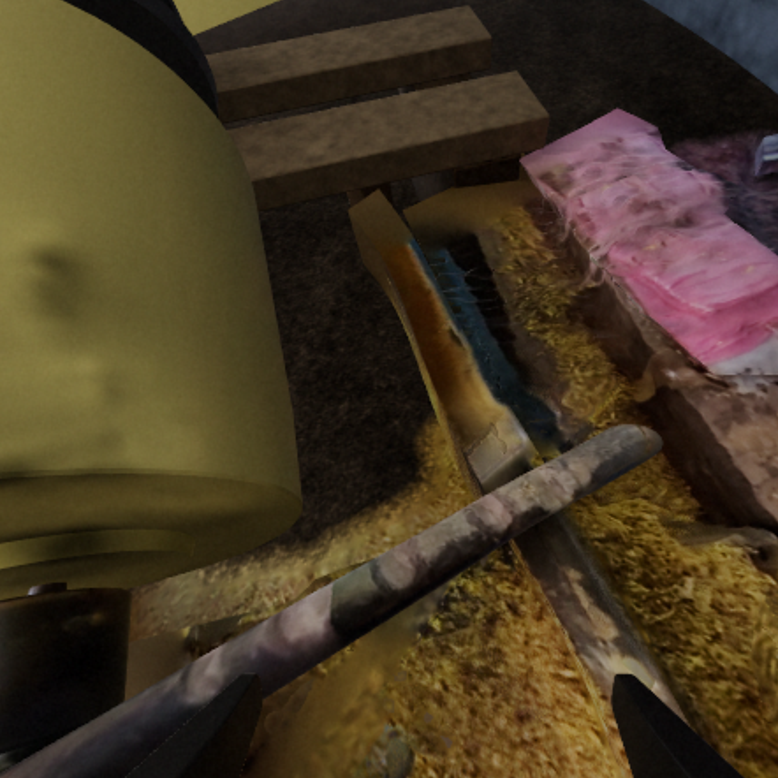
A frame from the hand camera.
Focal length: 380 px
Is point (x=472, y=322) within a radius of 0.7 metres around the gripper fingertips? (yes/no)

yes

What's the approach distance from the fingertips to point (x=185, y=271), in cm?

21.1 centimetres

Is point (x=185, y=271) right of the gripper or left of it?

left

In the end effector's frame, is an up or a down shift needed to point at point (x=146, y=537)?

down

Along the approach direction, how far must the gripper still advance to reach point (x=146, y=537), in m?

0.156 metres

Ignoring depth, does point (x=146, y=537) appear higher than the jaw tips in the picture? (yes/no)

yes

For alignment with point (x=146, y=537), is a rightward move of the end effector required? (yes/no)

no

